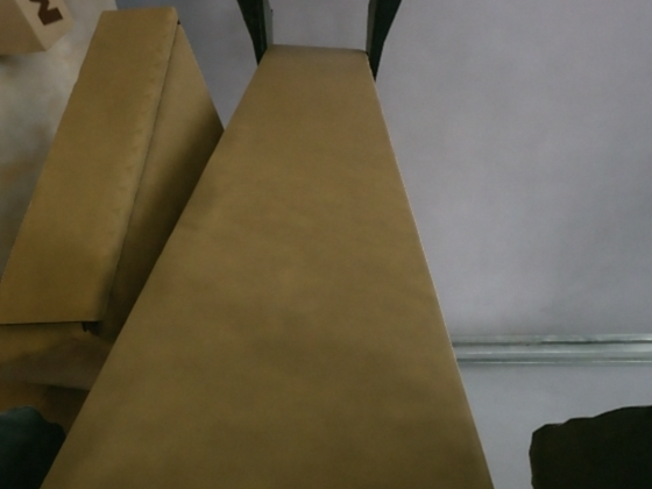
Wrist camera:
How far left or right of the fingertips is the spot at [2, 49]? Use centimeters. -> It comes to 13.3 cm left.
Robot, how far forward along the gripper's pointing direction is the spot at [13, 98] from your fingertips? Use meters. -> 0.129 m.
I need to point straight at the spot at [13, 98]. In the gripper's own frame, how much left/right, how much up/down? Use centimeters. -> It's 14.3 cm left and 8.2 cm up in the gripper's frame.
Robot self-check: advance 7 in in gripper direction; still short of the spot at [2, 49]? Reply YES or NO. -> NO
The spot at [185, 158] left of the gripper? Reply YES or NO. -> YES
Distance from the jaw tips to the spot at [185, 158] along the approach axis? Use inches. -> It's 3.9 in.
